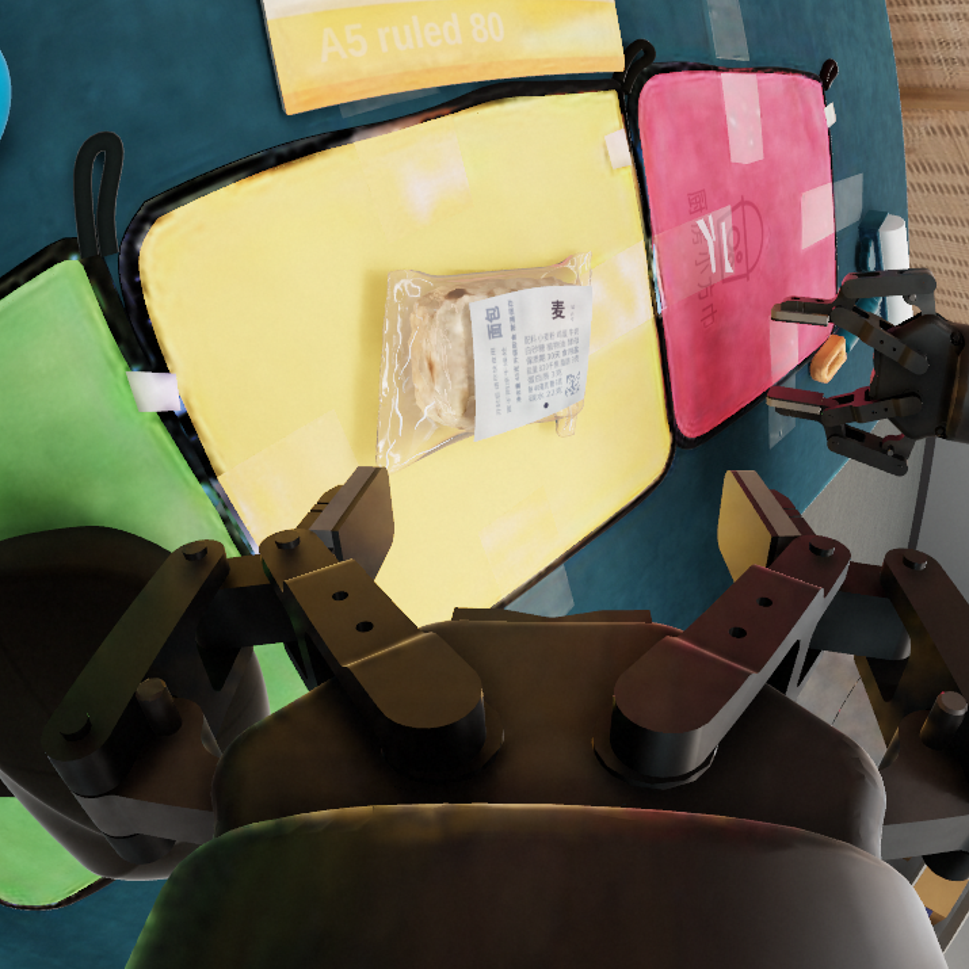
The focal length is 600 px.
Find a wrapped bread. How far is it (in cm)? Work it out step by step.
Position in the image: (496, 327)
Opposite edges: (475, 272), (491, 436)
Size in pixels = √((491 − 475)² + (436 − 272)²) = 165 px
Actual size ≈ 7.9 cm
Depth = focal length × actual size / size in pixels = 600 × 7.9 / 165 = 28.7 cm
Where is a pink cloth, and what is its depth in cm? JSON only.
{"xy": [725, 134], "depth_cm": 38.6}
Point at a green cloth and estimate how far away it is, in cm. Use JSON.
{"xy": [33, 362], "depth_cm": 17.4}
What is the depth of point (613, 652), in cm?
8.1
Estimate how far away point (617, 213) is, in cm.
34.5
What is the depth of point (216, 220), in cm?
20.8
